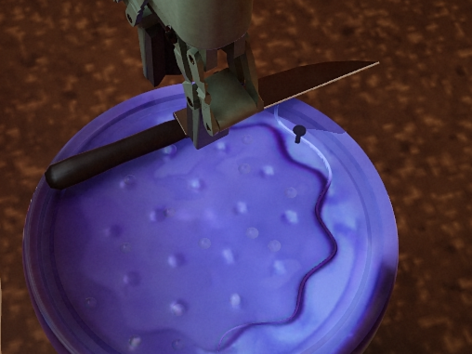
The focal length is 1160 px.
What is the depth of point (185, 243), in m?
0.71
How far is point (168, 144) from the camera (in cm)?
74.1
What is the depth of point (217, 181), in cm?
73.7
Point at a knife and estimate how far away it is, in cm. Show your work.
Pixel: (65, 175)
Endpoints: (115, 142), (124, 163)
Size in pixels = sqrt((124 - 115)^2 + (163 - 142)^2) = 23 px
Physical size ≈ 1.5 cm
Depth = focal length * physical size / size in pixels = 1160 * 1.5 / 23 = 75.7 cm
